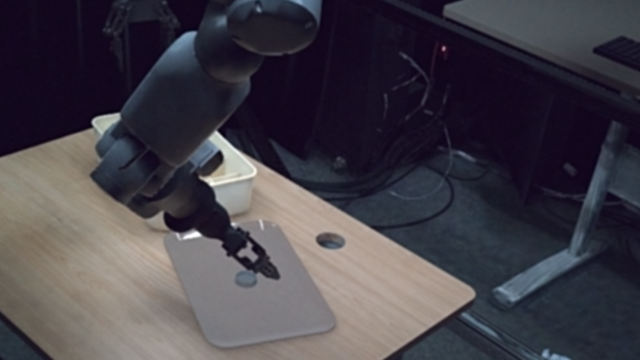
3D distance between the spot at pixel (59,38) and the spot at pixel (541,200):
1.58 m
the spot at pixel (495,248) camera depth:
2.80 m
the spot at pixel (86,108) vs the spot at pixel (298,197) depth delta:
1.18 m
